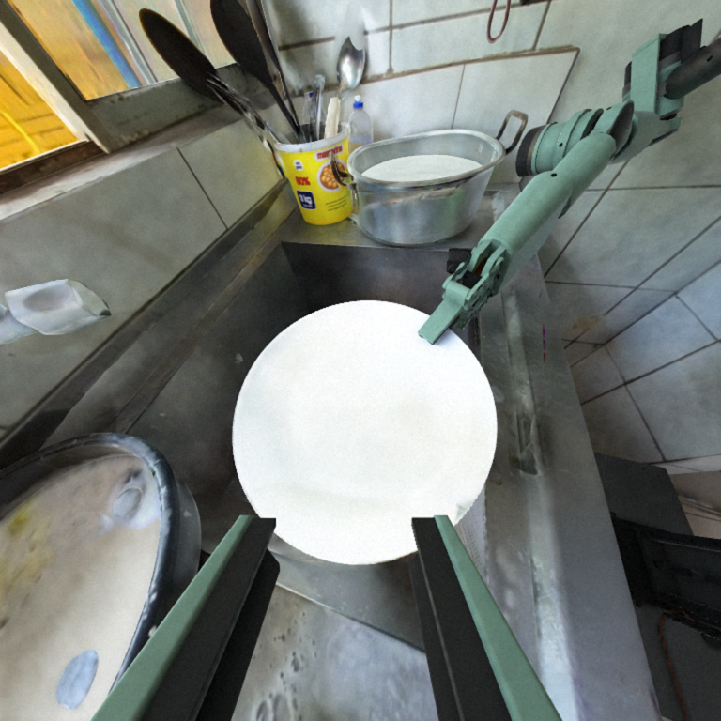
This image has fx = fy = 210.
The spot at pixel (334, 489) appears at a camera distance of 19.5 centimeters.
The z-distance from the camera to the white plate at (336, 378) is 25.5 centimeters.
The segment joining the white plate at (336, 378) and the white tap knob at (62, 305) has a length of 25.3 centimeters.
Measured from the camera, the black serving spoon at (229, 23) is 43.8 centimeters away.
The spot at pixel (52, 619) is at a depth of 18.4 centimeters.
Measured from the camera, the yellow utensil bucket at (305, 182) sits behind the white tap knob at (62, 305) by 33.3 centimeters.
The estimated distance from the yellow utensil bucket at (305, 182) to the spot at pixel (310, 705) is 80.3 centimeters.
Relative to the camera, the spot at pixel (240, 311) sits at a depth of 48.8 centimeters.
